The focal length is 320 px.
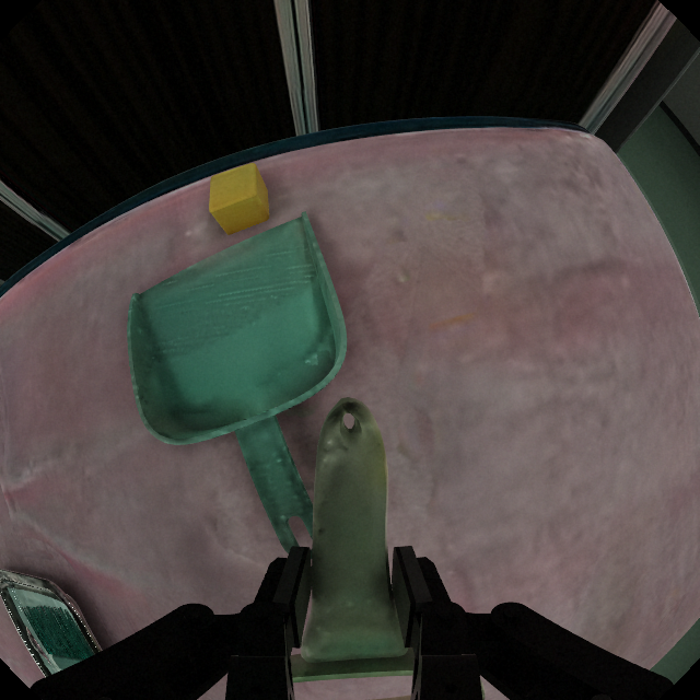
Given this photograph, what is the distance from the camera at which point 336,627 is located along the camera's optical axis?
9.0cm

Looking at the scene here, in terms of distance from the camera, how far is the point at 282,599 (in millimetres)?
72

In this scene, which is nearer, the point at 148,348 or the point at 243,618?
the point at 243,618

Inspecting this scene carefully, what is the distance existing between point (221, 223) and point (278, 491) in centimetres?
18.0

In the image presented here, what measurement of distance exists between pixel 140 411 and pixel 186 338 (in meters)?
0.060

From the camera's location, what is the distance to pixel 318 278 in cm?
20.5

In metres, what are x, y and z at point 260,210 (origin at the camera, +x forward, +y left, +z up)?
(0.209, 0.064, 0.100)

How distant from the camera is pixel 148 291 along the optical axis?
20.8cm

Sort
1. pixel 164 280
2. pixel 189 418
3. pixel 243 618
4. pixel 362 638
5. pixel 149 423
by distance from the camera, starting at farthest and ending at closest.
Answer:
1. pixel 164 280
2. pixel 189 418
3. pixel 149 423
4. pixel 362 638
5. pixel 243 618

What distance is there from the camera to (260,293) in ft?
0.674

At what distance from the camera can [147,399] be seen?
17.1cm

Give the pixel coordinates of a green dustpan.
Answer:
(199, 348)

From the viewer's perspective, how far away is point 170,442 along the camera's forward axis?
157 millimetres

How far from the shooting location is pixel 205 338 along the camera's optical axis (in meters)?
0.199

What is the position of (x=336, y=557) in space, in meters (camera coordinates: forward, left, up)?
(0.099, 0.005, -0.075)

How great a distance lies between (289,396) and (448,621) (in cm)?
15.2

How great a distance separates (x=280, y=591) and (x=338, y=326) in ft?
0.431

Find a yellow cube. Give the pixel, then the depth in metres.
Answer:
(234,212), 0.200 metres

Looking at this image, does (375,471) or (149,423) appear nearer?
(375,471)
